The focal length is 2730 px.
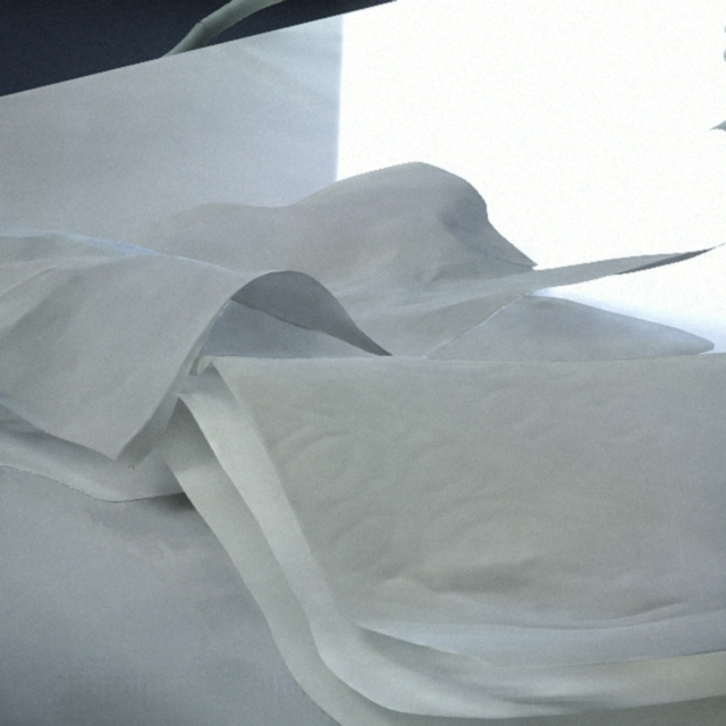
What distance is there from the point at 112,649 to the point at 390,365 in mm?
109

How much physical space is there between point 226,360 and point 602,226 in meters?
0.269

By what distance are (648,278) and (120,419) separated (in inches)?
8.92

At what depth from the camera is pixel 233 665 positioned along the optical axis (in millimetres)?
503

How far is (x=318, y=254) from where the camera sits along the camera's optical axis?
2.422ft

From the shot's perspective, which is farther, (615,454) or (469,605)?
(615,454)

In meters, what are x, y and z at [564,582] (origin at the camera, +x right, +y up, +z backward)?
(0.039, -0.043, -0.529)

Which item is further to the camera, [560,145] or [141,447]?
[560,145]

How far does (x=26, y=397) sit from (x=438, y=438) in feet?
0.330

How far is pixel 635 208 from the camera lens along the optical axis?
84.1cm

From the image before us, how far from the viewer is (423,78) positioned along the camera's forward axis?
101.4 cm

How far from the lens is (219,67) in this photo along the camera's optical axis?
101.9 centimetres

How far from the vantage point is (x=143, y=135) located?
2.977 feet

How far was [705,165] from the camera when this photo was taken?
89.9cm

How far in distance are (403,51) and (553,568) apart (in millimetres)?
552

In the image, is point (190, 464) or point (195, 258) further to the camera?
point (195, 258)

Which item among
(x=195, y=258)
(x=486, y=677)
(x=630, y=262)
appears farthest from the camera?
(x=195, y=258)

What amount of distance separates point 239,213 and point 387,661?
10.98 inches

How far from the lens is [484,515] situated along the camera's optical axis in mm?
546

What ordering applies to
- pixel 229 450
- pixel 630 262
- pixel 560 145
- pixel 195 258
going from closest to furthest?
pixel 229 450 → pixel 630 262 → pixel 195 258 → pixel 560 145

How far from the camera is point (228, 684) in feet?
1.622

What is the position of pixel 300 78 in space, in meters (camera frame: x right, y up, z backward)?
(-0.023, 0.105, -1.005)

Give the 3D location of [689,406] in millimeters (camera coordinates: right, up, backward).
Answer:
(74, -10, -615)
